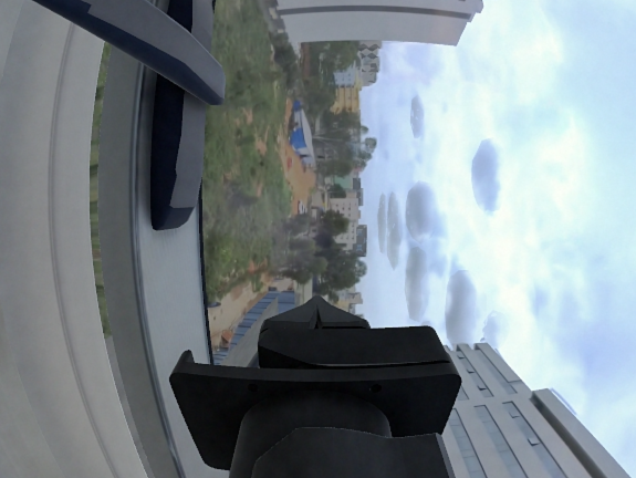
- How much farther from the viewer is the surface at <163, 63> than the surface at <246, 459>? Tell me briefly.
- My estimate is 37 mm.
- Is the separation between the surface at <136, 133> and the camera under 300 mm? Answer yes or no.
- yes
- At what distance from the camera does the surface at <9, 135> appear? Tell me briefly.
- I'd say 151 mm.
